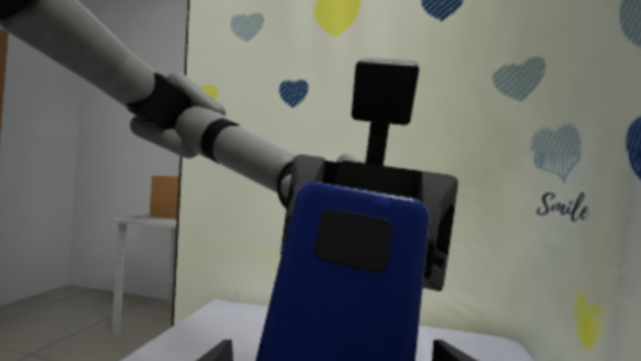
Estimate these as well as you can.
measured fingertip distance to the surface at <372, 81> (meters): 0.162
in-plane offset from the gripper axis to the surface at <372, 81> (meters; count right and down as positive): 0.033, -0.106
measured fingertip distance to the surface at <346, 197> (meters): 0.056
